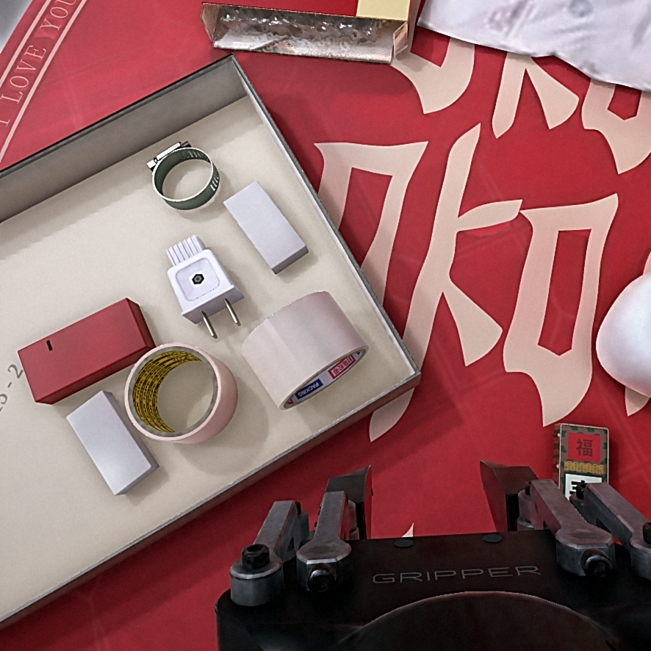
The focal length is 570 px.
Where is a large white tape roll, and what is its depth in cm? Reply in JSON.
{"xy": [301, 358], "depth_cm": 26.0}
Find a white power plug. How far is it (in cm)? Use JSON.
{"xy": [186, 275], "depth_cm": 30.9}
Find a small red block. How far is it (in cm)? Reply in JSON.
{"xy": [117, 346], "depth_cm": 30.4}
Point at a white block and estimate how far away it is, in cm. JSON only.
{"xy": [123, 444], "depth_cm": 29.4}
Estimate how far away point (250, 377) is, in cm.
31.2
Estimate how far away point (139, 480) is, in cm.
29.6
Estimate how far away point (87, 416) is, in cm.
29.9
